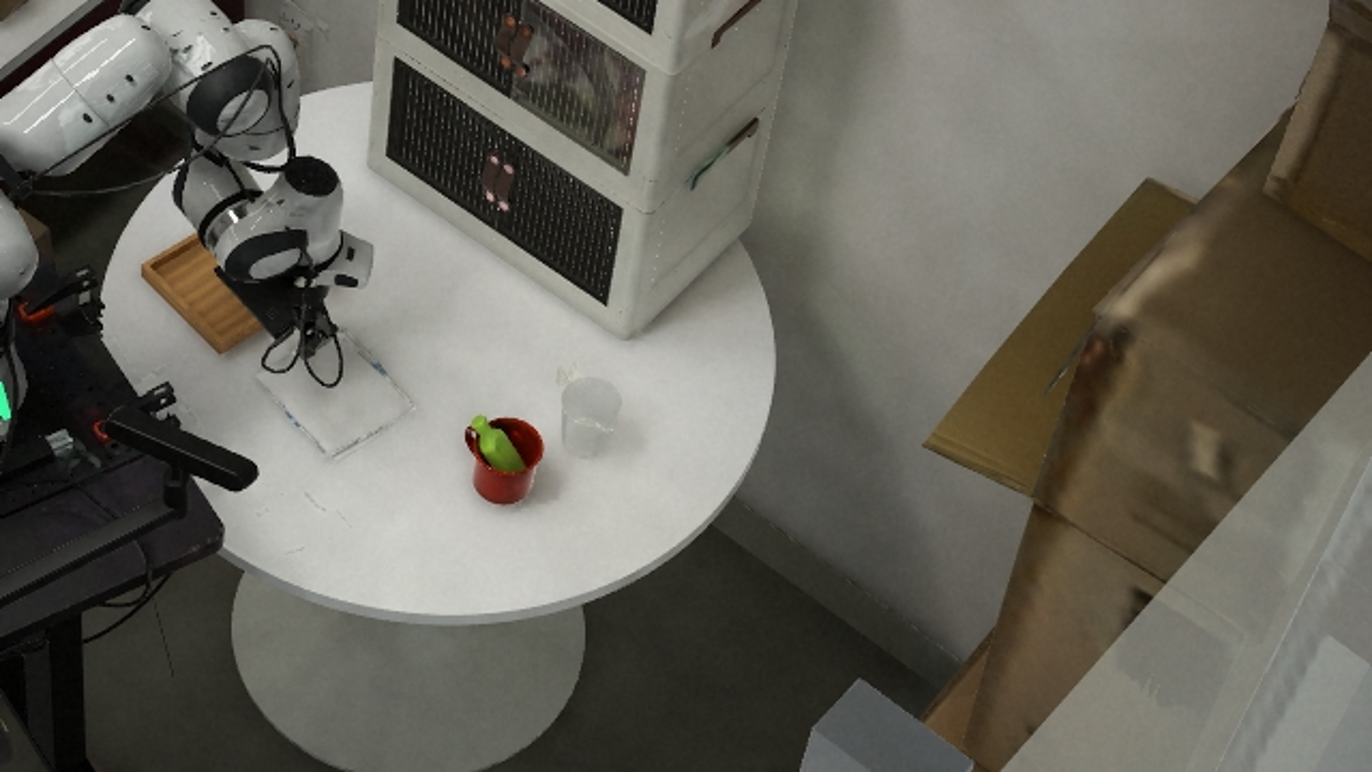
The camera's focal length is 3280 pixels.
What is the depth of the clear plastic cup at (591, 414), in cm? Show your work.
Real size ≈ 10.4 cm
Edge pixels: (587, 375), (596, 454)
Size in the image = √((596 - 587)² + (454 - 375)²) = 80 px
Distance = focal length × real size / size in the image = 3280 × 10.4 / 80 = 426.4 cm
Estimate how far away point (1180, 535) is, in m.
3.57
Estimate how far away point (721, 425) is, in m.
4.39
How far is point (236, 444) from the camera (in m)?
4.28
